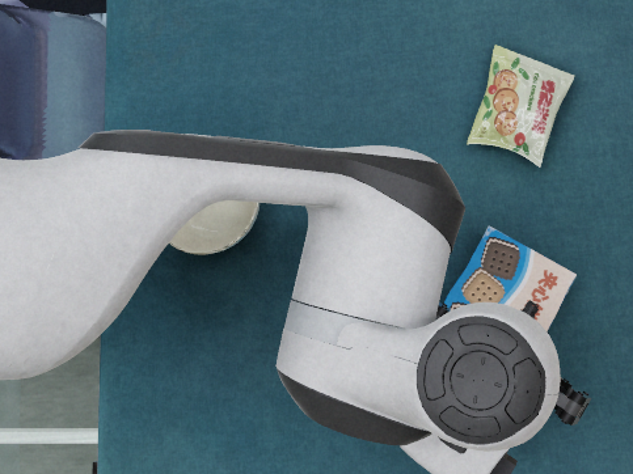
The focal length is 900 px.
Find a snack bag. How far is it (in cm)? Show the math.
Location: (519, 126)
Edges: (505, 147), (534, 60)
Size in the image = √((534 - 505)² + (147 - 60)²) = 92 px
Real size ≈ 10.1 cm
Distance from the camera = focal length · real size / size in the image = 900 · 10.1 / 92 = 98.8 cm
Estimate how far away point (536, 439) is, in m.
0.899
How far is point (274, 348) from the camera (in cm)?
96.1
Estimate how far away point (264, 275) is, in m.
0.983
